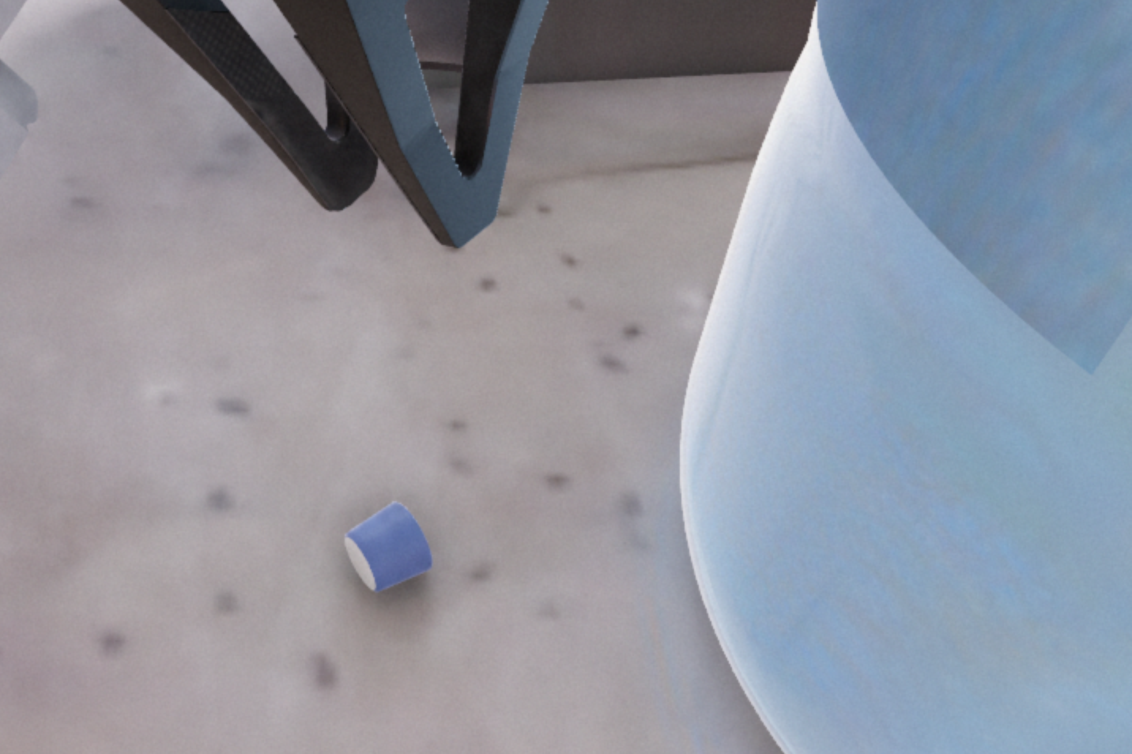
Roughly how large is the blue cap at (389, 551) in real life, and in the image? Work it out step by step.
Real span ≈ 1.8 cm
Endpoints: (371, 516), (404, 581)
Span in the image = sqrt((404 - 371)^2 + (581 - 516)^2) = 73 px
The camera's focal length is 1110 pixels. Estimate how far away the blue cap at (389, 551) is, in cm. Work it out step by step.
Depth = focal length * real span / span in the image = 1110 * 1.8 / 73 = 27.4 cm
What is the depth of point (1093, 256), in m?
0.14
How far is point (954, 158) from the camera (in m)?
0.15
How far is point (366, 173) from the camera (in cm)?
25.2
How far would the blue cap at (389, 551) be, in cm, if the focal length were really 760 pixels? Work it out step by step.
Depth = focal length * real span / span in the image = 760 * 1.8 / 73 = 18.7 cm
